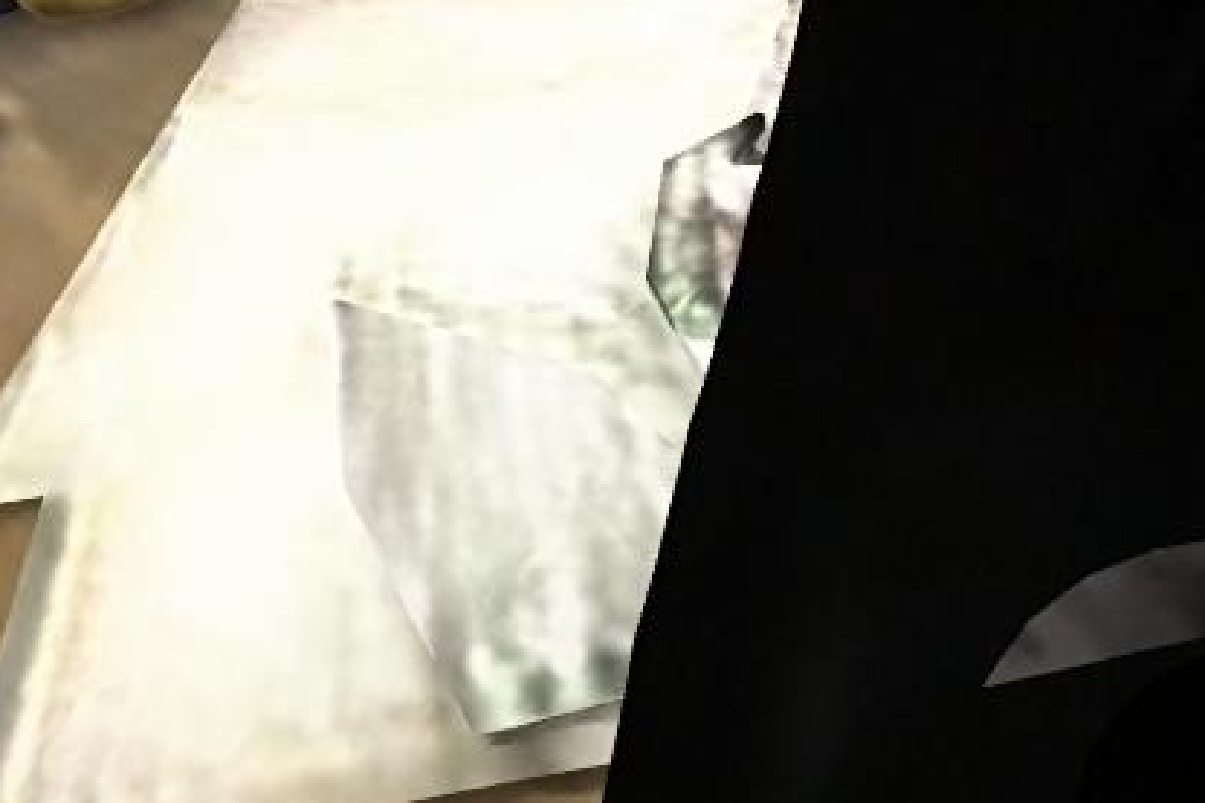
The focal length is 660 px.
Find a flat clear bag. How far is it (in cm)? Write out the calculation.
Pixel: (554, 517)
Edge pixels: (435, 663), (513, 348)
Size in pixels = sqrt((513 - 435)^2 + (663 - 348)^2) = 325 px
Real size: about 3.6 cm
Distance = focal length * real size / size in pixels = 660 * 3.6 / 325 = 7.3 cm
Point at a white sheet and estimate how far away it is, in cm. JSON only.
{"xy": [459, 146], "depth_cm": 11.0}
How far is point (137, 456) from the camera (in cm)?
8.4
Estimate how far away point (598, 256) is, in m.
0.09
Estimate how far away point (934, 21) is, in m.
0.02
